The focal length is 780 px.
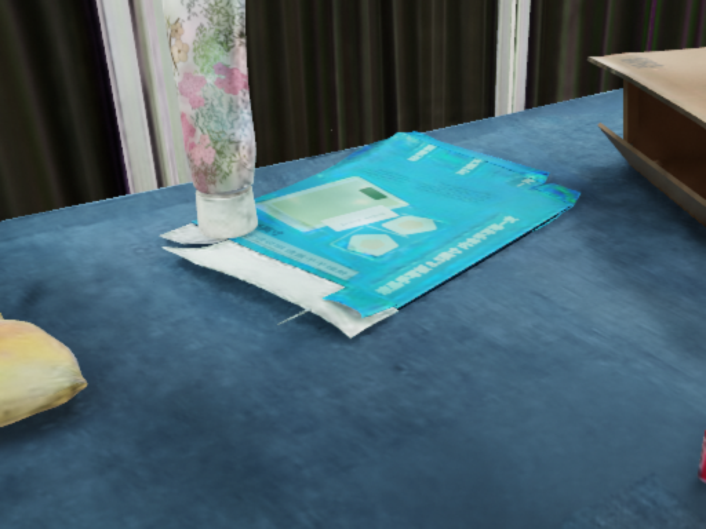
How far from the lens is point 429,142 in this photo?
54.9cm

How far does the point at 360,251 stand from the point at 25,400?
0.184m

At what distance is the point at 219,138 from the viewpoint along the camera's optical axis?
1.334 ft

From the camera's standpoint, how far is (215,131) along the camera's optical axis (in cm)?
40.6

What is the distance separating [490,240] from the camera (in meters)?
0.414

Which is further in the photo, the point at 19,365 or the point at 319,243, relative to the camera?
the point at 319,243

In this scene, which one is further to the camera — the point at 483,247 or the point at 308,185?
the point at 308,185

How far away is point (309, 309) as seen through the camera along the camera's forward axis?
335 mm

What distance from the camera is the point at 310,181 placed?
1.667 feet

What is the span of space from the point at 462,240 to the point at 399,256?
0.039m

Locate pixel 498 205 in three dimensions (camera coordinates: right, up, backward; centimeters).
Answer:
(8.4, 3.4, -45.2)

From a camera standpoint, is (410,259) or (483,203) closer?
(410,259)

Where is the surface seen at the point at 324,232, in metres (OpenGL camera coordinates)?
(-0.016, 0.018, -0.432)

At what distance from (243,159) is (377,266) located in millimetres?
93

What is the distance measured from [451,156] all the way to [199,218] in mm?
185

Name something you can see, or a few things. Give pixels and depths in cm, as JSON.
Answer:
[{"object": "flat blue packaging", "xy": [401, 225], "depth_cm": 43.6}, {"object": "white floral tube", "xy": [225, 134], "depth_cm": 40.6}]

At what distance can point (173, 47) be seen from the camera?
39.9cm

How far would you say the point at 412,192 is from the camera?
1.583ft
